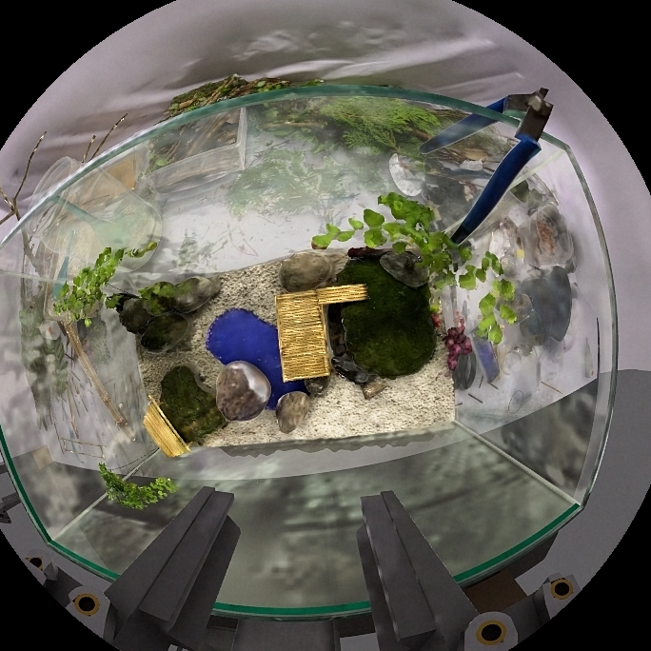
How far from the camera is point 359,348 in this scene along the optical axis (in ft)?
0.930

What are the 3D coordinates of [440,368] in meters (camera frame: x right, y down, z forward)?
(0.143, 0.052, 0.290)

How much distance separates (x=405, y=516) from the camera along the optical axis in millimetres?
59

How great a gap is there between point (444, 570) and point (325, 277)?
267 millimetres

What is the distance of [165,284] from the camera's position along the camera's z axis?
27.1 cm

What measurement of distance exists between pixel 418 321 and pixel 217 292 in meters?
0.258

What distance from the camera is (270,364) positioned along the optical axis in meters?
0.330

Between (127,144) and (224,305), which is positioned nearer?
(127,144)

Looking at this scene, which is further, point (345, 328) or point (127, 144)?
point (345, 328)

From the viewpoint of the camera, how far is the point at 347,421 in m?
0.306

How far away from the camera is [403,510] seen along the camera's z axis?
0.203 feet

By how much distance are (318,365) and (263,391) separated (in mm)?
74

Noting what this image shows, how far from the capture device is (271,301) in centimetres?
31.6

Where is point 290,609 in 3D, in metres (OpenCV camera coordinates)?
(-0.016, 0.148, 0.070)

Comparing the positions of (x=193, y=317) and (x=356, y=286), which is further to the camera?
(x=193, y=317)

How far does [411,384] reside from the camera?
29.5 centimetres

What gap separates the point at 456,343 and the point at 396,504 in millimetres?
228
